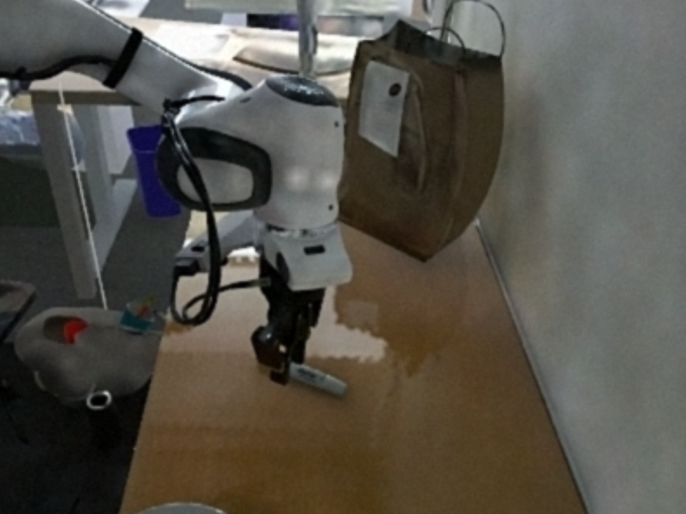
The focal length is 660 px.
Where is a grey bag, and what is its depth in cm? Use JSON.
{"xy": [120, 348], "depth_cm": 190.2}
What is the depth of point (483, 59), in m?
1.061
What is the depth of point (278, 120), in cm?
59.0
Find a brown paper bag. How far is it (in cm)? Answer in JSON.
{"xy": [422, 89], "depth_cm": 109.8}
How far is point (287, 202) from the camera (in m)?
0.635
